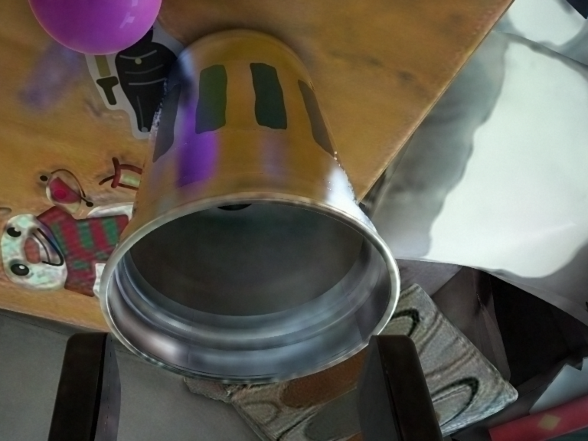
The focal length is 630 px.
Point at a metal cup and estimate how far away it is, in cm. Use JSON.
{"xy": [237, 133], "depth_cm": 20.2}
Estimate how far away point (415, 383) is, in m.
0.101
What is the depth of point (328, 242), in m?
0.249
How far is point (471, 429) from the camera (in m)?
1.355
